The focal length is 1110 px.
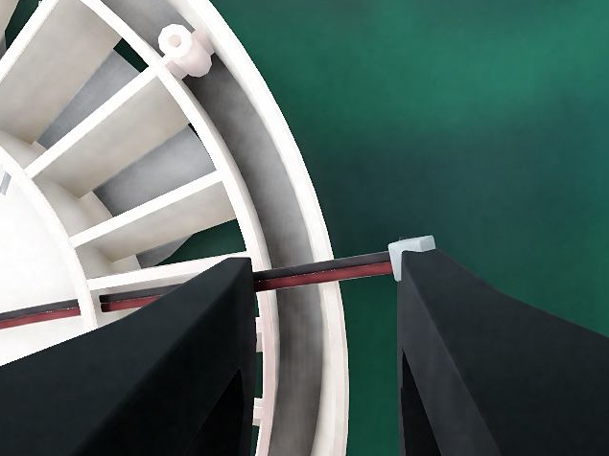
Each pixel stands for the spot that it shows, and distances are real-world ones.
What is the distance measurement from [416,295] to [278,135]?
0.036 m

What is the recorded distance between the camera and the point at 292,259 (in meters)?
0.160

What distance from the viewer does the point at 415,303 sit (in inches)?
3.79

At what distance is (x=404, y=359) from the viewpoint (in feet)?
0.379

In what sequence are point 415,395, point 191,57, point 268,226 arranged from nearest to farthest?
1. point 415,395
2. point 191,57
3. point 268,226

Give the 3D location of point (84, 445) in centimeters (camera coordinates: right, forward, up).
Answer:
(-1.2, 6.4, -1.2)

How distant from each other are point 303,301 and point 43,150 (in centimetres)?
4.4

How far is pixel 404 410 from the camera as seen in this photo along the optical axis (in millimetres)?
114

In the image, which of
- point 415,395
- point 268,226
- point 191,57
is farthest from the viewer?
point 268,226

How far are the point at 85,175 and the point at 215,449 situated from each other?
55mm

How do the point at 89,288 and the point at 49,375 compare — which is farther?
the point at 89,288

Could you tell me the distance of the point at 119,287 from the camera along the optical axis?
0.156 metres

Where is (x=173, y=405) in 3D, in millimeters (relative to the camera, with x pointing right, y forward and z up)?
(-10, 85, -14)

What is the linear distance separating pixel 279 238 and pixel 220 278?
48 mm

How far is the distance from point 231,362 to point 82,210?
5.7 cm

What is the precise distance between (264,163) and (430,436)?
0.060m

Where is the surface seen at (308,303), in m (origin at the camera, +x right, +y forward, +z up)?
(0.001, 0.160, -0.011)

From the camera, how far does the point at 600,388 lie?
6.4cm

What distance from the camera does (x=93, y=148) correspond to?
0.152 meters

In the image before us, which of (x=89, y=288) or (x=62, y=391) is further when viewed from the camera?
(x=89, y=288)

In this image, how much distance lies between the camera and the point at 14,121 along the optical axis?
15.5cm

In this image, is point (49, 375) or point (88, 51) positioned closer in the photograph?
point (49, 375)

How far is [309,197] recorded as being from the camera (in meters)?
0.125
